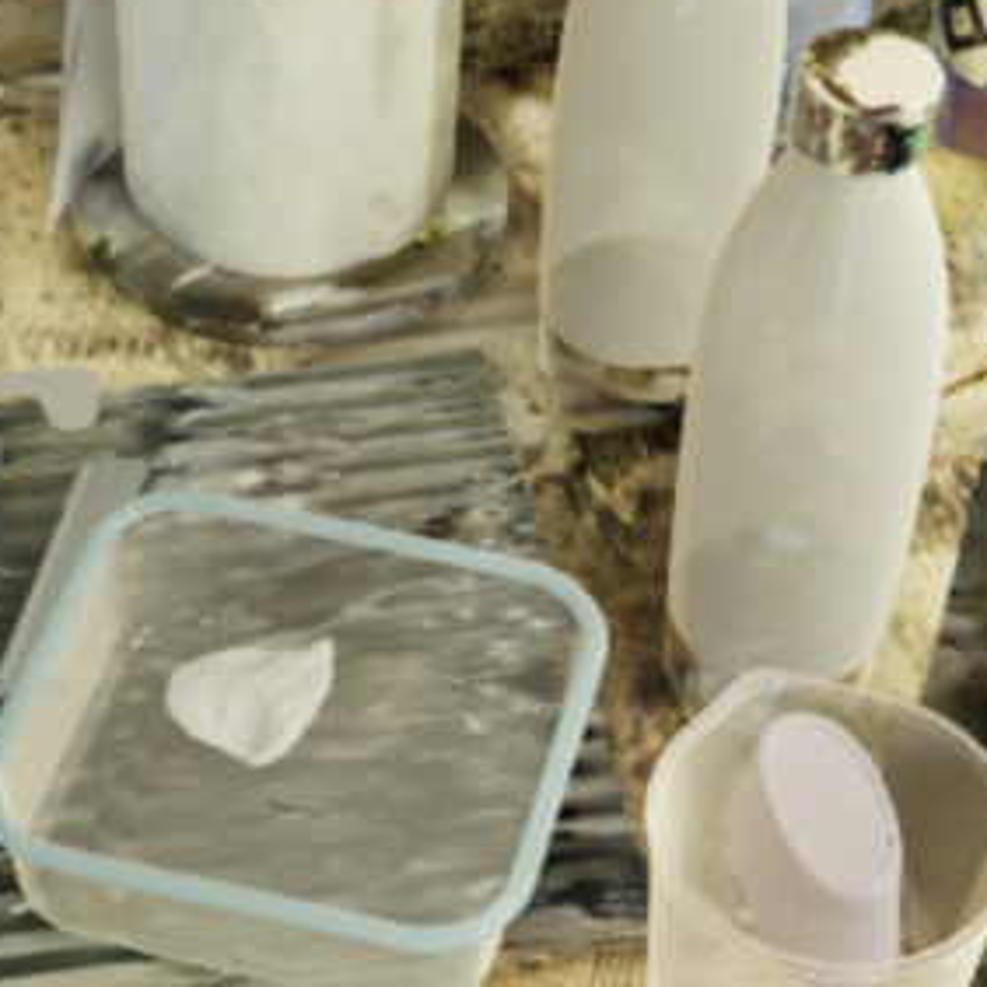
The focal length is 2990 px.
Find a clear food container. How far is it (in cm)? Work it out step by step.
Location: (491, 719)
Edges: (18, 676), (559, 811)
Span in pixels = √((559 - 18)² + (811 - 676)²) = 558 px
Real span ≈ 18.7 cm
Depth = focal length · real span / span in pixels = 2990 · 18.7 / 558 = 100.2 cm
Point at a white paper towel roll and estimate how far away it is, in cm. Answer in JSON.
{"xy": [302, 120], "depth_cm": 116.5}
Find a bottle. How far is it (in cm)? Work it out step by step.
Location: (820, 246)
Edges: (693, 357), (941, 392)
Span in pixels = √((941 - 693)² + (392 - 357)²) = 250 px
Real span ≈ 8.0 cm
Depth = focal length · real span / span in pixels = 2990 · 8.0 / 250 = 95.7 cm
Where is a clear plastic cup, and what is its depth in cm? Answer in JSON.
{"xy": [820, 915], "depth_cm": 92.6}
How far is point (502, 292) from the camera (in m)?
1.246
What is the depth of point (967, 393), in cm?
120.3
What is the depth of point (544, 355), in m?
1.199
